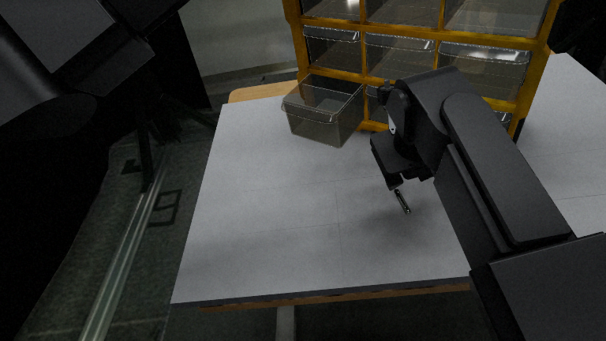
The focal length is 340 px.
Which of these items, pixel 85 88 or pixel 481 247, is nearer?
pixel 481 247

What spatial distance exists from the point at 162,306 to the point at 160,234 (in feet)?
1.055

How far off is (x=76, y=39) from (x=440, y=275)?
1.605ft

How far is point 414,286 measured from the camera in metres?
0.466

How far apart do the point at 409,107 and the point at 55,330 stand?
139.2cm

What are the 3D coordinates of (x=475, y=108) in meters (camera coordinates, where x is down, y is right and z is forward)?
(-0.055, 0.154, 0.306)

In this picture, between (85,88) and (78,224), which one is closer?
(85,88)

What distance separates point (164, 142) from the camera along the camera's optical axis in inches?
72.27

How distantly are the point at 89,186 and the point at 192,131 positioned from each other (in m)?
0.542

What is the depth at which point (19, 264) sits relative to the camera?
114.8cm

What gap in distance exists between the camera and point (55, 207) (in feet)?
4.307

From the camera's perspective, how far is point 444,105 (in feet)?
1.024

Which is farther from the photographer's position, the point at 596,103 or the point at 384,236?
the point at 596,103

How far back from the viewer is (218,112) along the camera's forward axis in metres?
1.957

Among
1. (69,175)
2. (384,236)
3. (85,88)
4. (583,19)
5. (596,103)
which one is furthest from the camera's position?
(583,19)

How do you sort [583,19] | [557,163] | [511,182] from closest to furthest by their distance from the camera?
[511,182] → [557,163] → [583,19]

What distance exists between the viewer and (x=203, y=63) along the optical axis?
6.976 ft

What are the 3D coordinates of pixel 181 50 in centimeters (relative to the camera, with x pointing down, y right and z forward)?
(-56.6, -57.3, 162.0)

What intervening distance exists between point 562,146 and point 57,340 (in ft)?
4.925

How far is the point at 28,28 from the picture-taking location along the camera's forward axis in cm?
31.1

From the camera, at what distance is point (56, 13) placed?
311 mm

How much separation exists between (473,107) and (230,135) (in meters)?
0.541

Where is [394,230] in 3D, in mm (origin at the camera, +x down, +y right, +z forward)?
(90, 138, 515)
